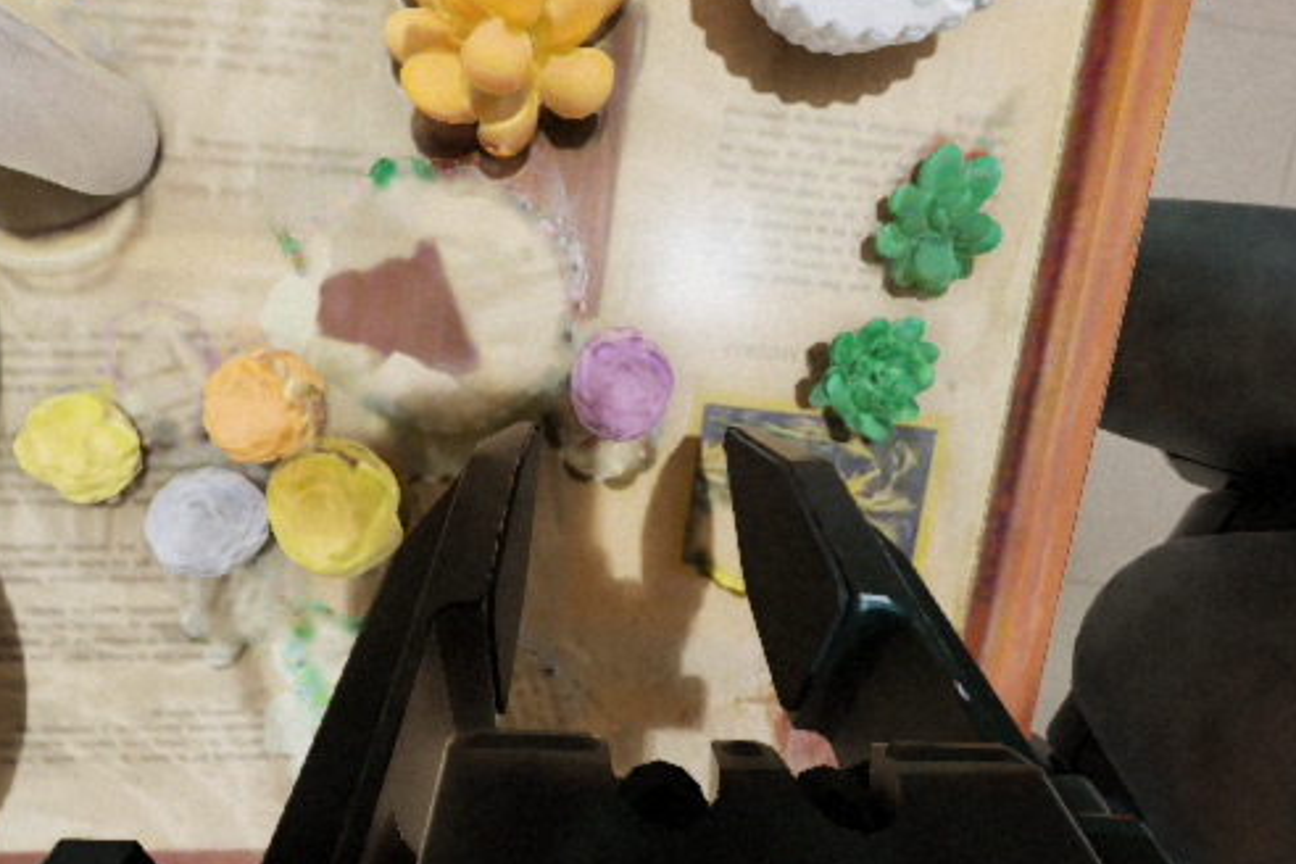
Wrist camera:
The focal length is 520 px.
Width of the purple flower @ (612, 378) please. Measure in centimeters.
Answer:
Roughly 2.3 cm
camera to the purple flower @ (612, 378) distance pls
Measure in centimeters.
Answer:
Roughly 11.8 cm
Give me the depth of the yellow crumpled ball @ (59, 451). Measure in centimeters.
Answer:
Roughly 12.0 cm
